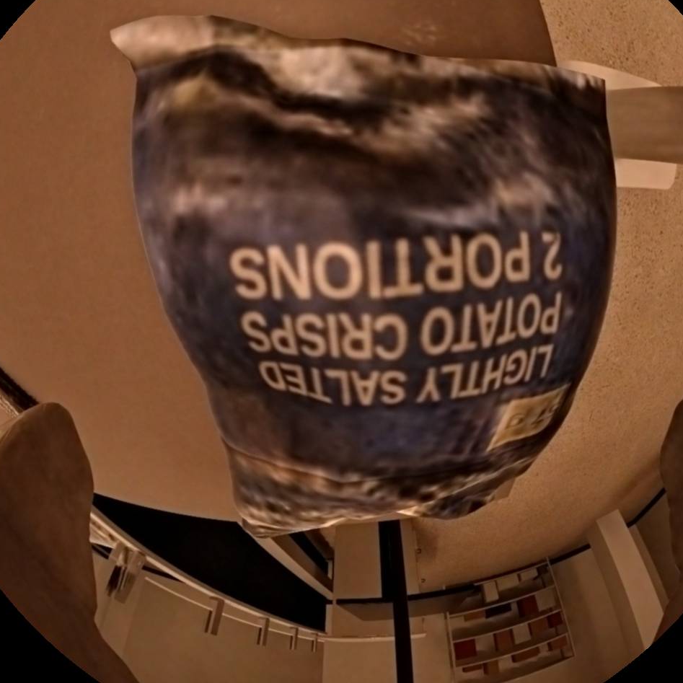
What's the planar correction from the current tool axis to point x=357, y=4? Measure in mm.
Left 12 millimeters and up 123 millimeters.
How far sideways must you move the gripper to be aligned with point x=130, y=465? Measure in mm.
Left 173 millimeters.
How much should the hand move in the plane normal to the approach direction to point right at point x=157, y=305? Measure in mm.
Left 90 millimeters and up 26 millimeters.
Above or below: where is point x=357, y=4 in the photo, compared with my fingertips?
Above.
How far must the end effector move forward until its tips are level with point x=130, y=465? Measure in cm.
7.2 centimeters.
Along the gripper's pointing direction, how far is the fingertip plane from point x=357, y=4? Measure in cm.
1.1 centimeters.
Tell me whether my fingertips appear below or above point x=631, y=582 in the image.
Above.
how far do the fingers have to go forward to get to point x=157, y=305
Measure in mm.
38 millimeters.
